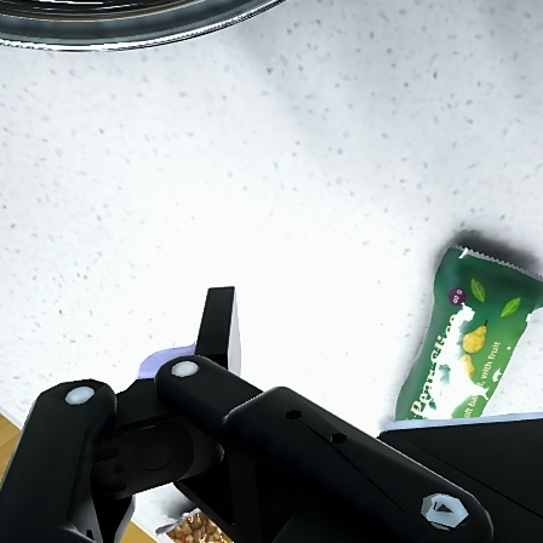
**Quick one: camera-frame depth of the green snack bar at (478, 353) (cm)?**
about 27.7 centimeters

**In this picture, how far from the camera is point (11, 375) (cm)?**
about 31.2 centimeters

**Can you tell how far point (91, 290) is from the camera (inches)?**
about 11.5 inches

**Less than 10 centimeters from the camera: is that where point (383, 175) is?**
no

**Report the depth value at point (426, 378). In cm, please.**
about 28.7 centimeters

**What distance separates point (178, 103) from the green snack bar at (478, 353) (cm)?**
about 17.5 centimeters

